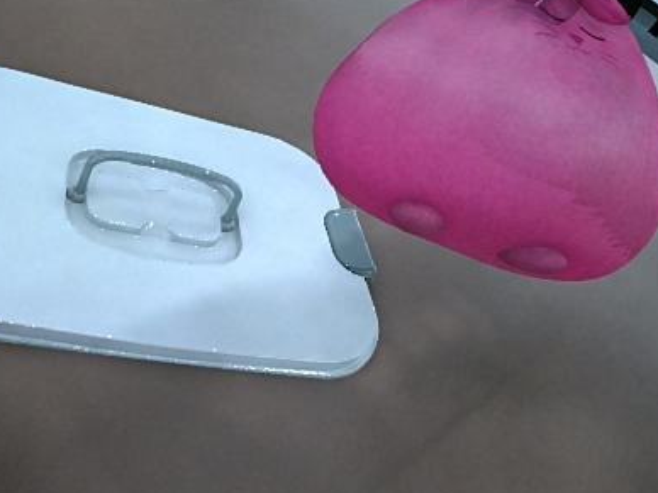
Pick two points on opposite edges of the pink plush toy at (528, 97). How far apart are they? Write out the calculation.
Real size ~ 16.9 cm
Opposite edges: (314, 114), (656, 87)
Apparent size = sqrt((656 - 314)**2 + (114 - 87)**2) = 343 px
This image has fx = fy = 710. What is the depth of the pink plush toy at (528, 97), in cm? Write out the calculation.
Depth = focal length * real size / apparent size = 710 * 16.9 / 343 = 35.0 cm
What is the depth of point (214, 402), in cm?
41.0
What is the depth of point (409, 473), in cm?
43.2
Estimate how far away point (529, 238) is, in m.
0.342
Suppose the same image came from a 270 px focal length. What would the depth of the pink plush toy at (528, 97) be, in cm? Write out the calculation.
Depth = focal length * real size / apparent size = 270 * 16.9 / 343 = 13.3 cm
